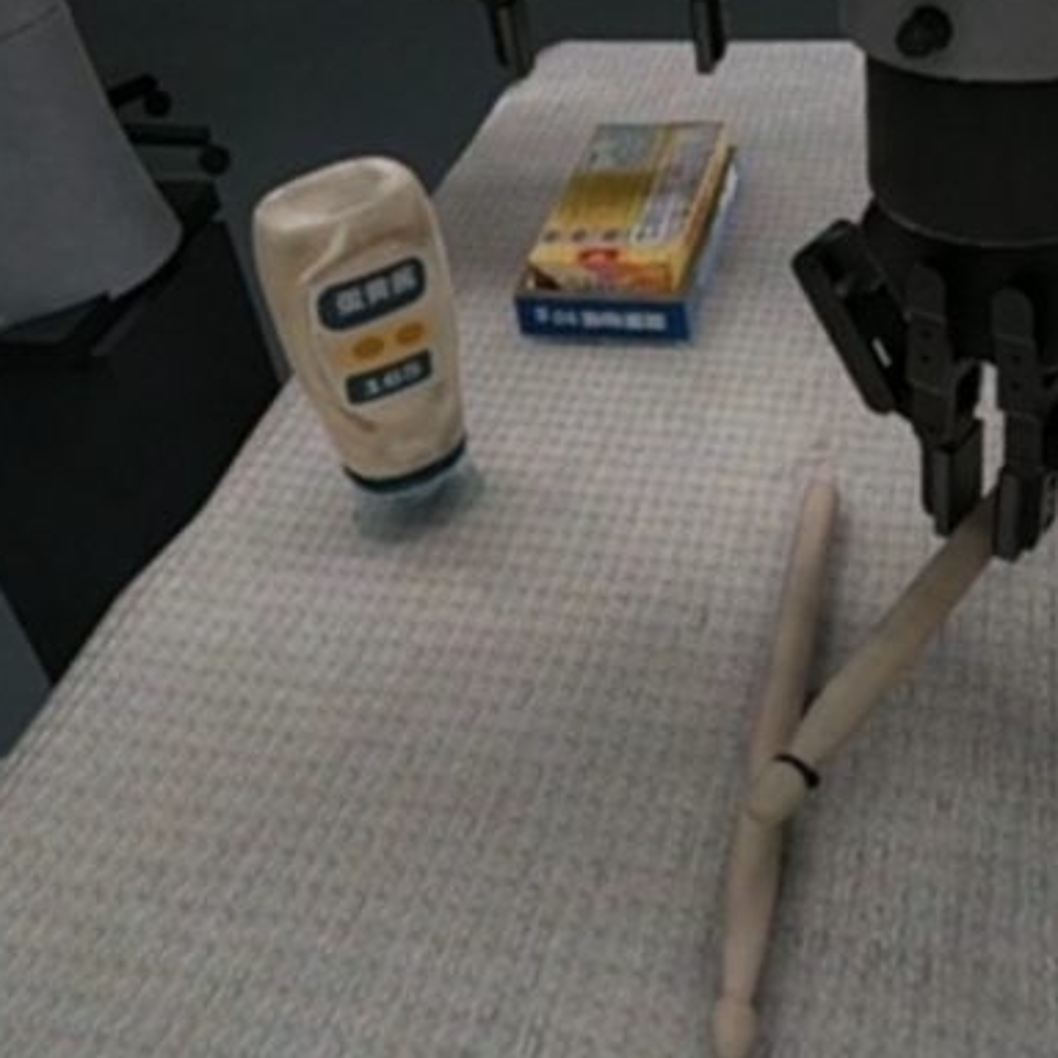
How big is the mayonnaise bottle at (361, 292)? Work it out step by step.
True size: about 12.2 cm
Endpoints: (320, 168), (420, 466)
Apparent size = sqrt((420 - 320)^2 + (466 - 168)^2) = 314 px
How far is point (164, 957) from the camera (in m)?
0.438
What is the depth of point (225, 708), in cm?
51.9
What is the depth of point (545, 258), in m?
0.673
